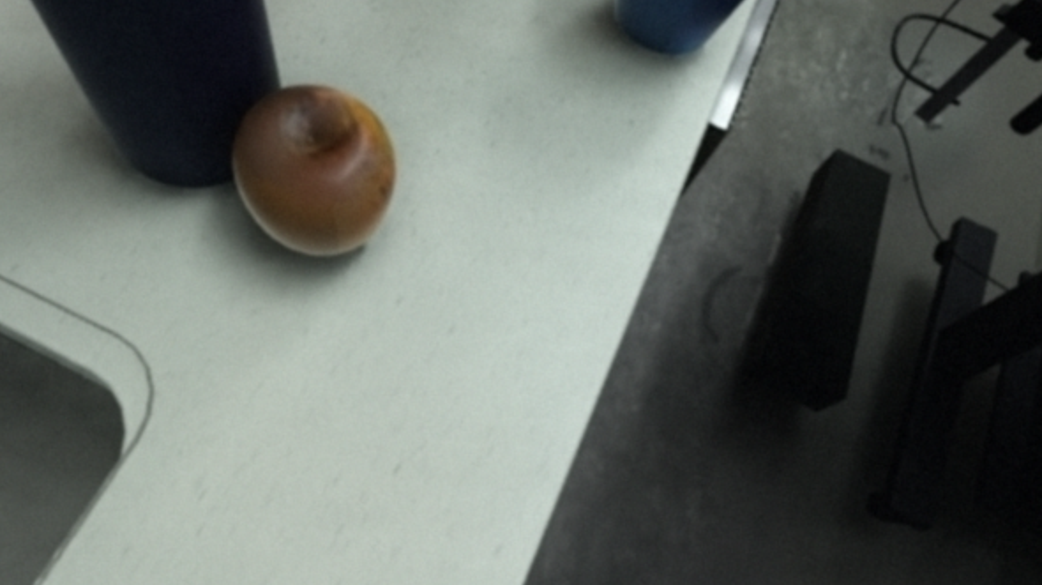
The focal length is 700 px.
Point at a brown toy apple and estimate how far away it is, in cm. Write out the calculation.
Pixel: (295, 165)
Endpoints: (315, 85), (315, 254)
Span in the image = 254 - 85 = 169 px
Actual span ≈ 6.1 cm
Distance from the camera = focal length · actual span / span in the image = 700 · 6.1 / 169 = 25.3 cm
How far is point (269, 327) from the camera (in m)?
0.271
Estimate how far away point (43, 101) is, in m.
0.302
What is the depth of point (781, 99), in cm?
151.8
